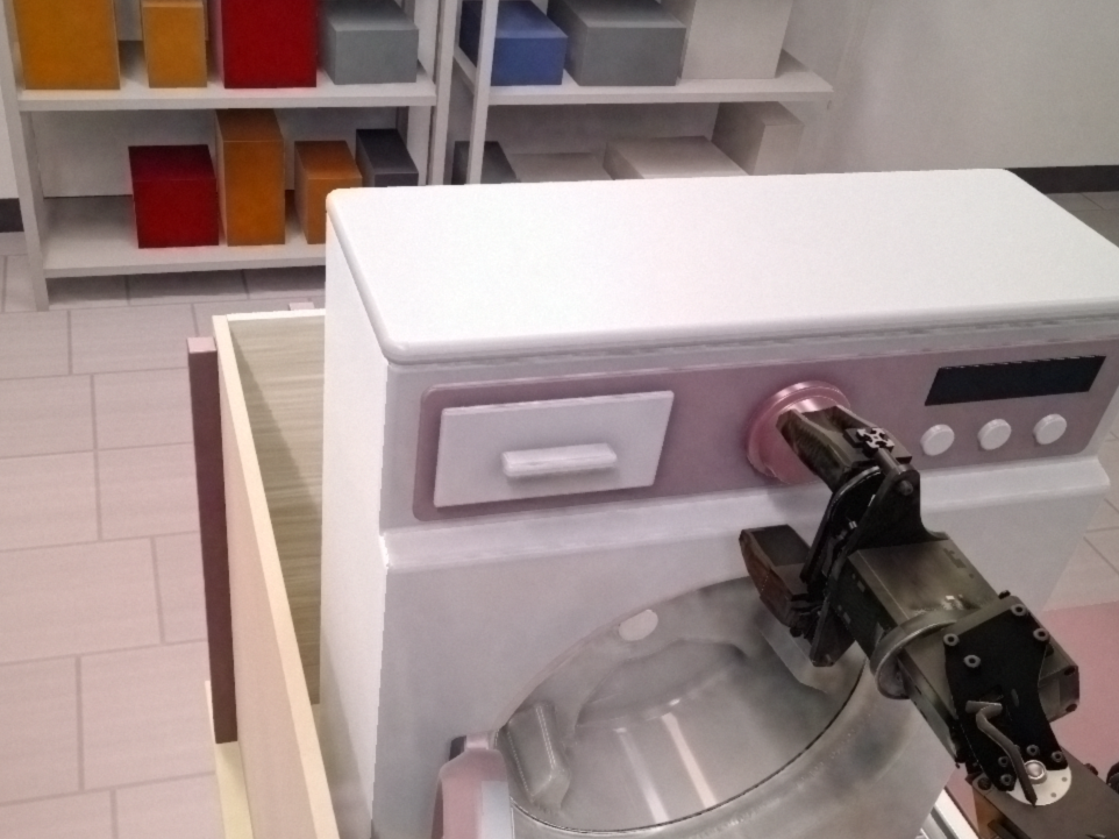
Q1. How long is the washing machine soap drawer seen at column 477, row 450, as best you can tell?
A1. 100 mm

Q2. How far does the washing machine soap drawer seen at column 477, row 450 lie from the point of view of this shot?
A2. 488 mm

